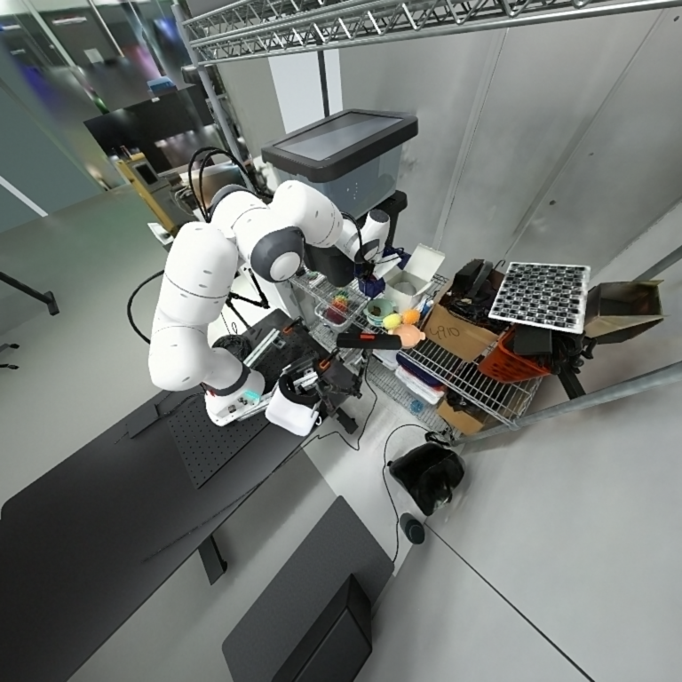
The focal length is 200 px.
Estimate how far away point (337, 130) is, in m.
0.820
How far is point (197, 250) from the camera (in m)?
0.336
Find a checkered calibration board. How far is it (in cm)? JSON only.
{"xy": [555, 290], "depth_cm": 60.5}
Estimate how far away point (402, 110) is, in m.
1.201
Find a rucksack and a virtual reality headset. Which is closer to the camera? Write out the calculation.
Rucksack: pixel (430, 464), depth ≈ 99.9 cm
Virtual reality headset: pixel (286, 410), depth ≈ 64.0 cm
Depths: 64.0 < 99.9
Closer: virtual reality headset
